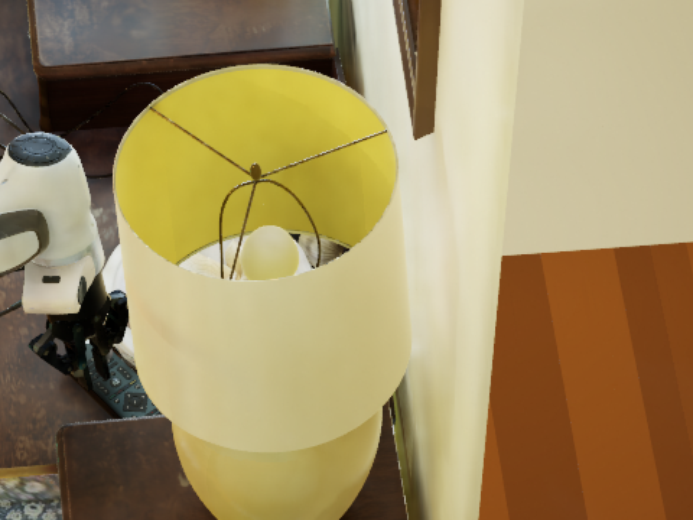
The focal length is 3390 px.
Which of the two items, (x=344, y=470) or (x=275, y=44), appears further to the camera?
(x=275, y=44)

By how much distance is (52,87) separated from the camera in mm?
4187

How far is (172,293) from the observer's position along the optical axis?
10.822 ft

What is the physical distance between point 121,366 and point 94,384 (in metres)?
0.042

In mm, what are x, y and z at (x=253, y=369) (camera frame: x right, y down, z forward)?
(-92, 108, 3346)

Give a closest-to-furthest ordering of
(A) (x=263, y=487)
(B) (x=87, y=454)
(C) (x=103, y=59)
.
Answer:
(A) (x=263, y=487) < (B) (x=87, y=454) < (C) (x=103, y=59)

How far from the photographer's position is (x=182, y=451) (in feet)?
11.836

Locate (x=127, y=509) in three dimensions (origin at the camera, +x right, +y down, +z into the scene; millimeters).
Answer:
(-243, 277, 3768)

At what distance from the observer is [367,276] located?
3.313 m

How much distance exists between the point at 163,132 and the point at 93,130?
0.830 meters

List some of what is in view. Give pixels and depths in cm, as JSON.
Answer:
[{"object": "lamp shade", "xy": [319, 384], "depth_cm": 338.2}]

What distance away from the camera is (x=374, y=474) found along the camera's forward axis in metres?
3.802

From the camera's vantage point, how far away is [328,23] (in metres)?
4.211

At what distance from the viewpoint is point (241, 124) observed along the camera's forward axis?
3490 millimetres

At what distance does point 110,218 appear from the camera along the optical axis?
417.3 cm

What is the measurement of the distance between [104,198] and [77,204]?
430mm

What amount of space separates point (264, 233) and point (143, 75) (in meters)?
0.829

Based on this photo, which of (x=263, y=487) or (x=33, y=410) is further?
(x=33, y=410)
